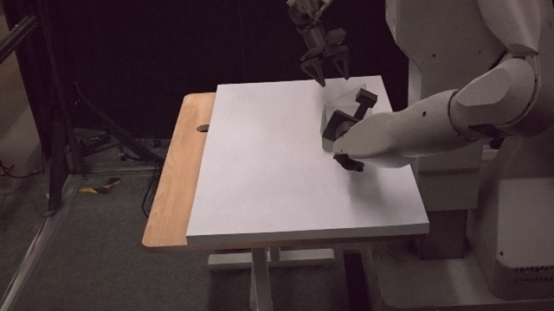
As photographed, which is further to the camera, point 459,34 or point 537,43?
point 459,34

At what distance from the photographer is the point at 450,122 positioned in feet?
3.880

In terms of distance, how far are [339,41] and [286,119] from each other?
0.828ft

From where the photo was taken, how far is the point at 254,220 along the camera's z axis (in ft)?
4.821

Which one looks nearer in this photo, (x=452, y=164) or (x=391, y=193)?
(x=391, y=193)

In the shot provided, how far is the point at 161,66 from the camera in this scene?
2.932 meters

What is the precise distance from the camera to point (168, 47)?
2890 mm

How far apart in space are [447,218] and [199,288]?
2.804 feet

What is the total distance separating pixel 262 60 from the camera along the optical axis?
2.992m

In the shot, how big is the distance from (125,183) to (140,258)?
54.4 centimetres

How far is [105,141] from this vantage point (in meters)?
3.170

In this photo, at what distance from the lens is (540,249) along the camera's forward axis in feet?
5.610

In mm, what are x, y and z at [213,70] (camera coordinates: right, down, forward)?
(-266, -356, 2935)

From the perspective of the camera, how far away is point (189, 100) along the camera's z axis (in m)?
2.099

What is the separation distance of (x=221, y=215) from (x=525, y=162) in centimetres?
80.7

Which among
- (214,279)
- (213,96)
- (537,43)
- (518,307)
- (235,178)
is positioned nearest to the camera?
(537,43)

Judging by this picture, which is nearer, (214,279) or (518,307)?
(518,307)

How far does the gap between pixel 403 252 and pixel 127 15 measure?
61.89 inches

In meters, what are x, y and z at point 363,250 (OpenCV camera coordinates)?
(0.292, 0.324, 2.379)

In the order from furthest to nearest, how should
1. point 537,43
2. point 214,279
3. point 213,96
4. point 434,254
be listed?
1. point 214,279
2. point 213,96
3. point 434,254
4. point 537,43

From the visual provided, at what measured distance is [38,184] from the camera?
2925 mm

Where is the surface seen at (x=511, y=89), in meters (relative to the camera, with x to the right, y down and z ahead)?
(0.352, -0.100, 1.057)

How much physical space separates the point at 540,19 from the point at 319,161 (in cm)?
69.7
